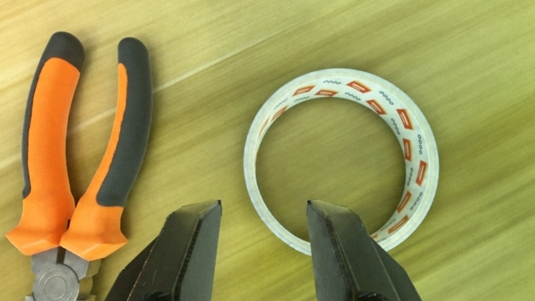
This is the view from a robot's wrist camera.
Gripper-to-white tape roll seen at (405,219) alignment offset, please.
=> 5.9 cm to the right; 1.9 cm down.
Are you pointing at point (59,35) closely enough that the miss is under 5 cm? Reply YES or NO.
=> NO.
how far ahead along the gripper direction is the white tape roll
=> 2.0 cm.
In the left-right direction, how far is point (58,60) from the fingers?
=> 9.0 cm to the left.
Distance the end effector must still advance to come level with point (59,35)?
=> 6.3 cm.
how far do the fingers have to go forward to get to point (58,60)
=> 5.7 cm.
